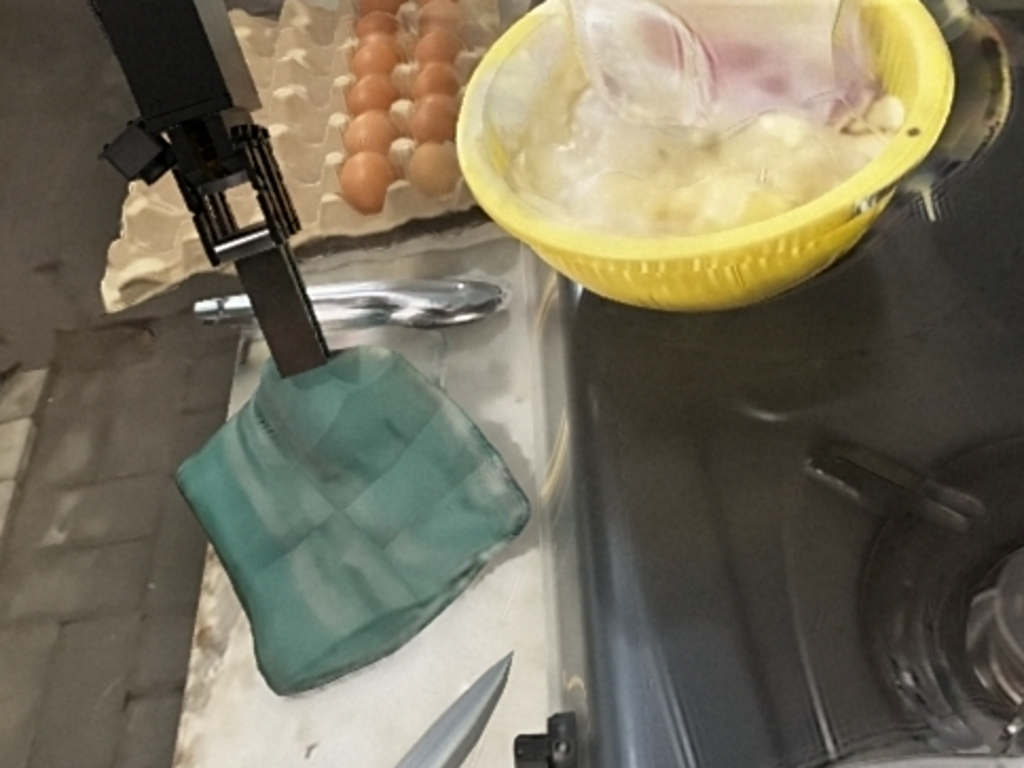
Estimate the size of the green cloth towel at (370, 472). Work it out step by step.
Actual size: about 16.1 cm
Opposite edges: (232, 591), (453, 402)
Size in pixels = sqrt((453 - 232)^2 + (591 - 402)^2) = 291 px
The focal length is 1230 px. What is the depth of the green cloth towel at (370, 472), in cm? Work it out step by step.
Distance = focal length * actual size / size in pixels = 1230 * 16.1 / 291 = 68.1 cm
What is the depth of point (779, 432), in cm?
53.2
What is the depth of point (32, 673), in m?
1.47
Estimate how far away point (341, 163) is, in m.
0.85
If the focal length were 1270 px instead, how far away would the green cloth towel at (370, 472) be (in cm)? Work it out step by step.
Distance = focal length * actual size / size in pixels = 1270 * 16.1 / 291 = 70.3 cm
